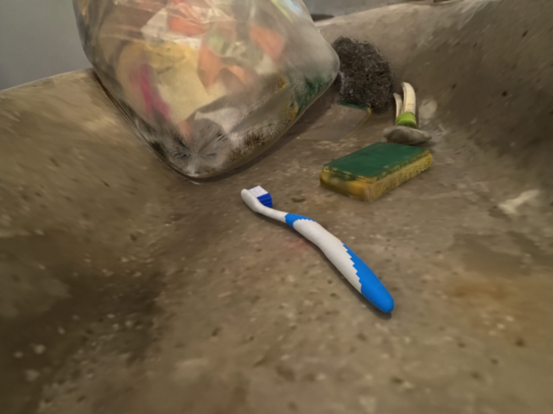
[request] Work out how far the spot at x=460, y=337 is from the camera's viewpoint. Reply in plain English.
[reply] I'd say 0.177 m.
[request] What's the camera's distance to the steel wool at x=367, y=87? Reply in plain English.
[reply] It's 0.519 m away.
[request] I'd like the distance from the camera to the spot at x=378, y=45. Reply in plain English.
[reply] It's 0.572 m away.
